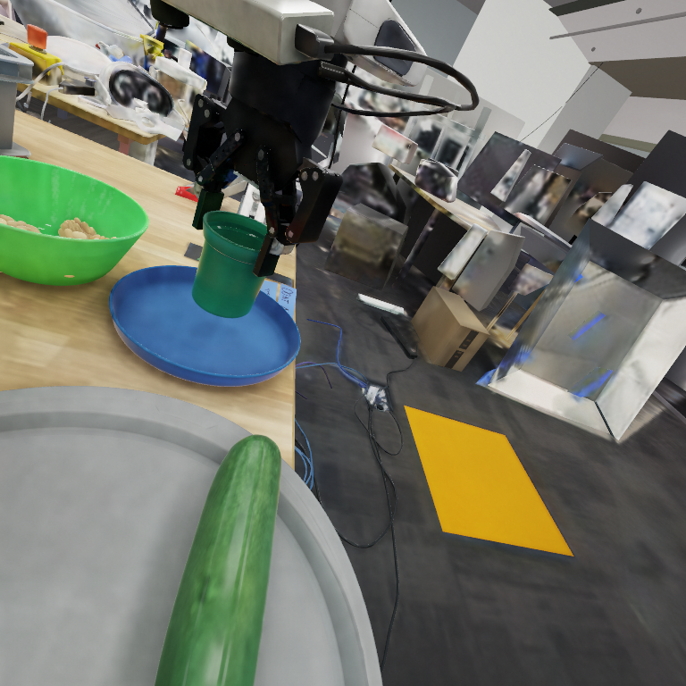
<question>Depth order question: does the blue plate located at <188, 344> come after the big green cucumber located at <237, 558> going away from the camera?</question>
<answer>Yes.</answer>
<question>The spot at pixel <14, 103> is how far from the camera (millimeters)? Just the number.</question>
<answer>479</answer>
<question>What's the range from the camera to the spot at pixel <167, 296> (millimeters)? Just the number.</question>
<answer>412</answer>
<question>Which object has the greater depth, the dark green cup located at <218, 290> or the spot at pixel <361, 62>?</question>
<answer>dark green cup located at <218, 290></answer>
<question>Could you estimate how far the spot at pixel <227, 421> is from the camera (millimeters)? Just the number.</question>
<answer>299</answer>
